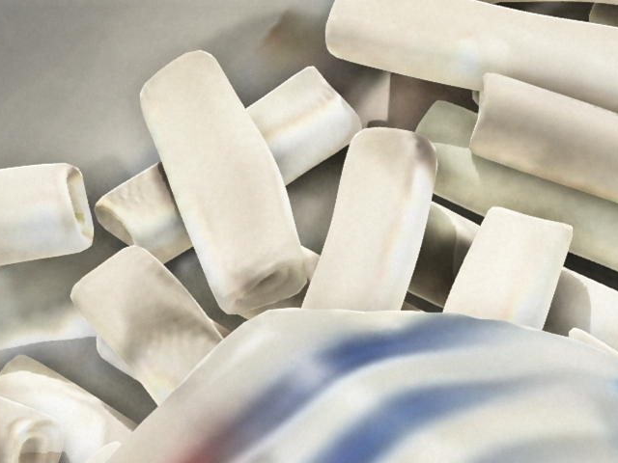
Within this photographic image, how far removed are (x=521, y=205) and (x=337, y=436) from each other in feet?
0.322

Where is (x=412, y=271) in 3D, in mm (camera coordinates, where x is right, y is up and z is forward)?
(21, -8, 489)

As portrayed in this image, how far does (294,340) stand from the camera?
0.441 m

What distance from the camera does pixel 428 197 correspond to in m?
0.492

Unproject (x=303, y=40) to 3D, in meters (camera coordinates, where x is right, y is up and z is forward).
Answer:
(-0.001, 0.043, 0.539)

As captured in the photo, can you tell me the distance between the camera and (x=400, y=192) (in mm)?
488

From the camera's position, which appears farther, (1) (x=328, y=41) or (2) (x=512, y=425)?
(1) (x=328, y=41)

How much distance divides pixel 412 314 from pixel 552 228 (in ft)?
0.165

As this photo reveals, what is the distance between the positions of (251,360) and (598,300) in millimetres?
89

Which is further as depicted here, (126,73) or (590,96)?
(126,73)

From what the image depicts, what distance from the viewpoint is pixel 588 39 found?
1.642ft

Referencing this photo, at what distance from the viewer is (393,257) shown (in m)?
0.483

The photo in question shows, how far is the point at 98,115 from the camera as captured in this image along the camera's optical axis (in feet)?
1.753

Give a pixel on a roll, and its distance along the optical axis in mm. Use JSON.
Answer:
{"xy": [202, 157], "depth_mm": 495}

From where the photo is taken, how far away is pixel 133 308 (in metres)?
0.482

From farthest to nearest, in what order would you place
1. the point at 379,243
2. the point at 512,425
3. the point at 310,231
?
1. the point at 310,231
2. the point at 379,243
3. the point at 512,425

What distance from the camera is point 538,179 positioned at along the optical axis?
0.505 metres

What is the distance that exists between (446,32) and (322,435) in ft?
0.373
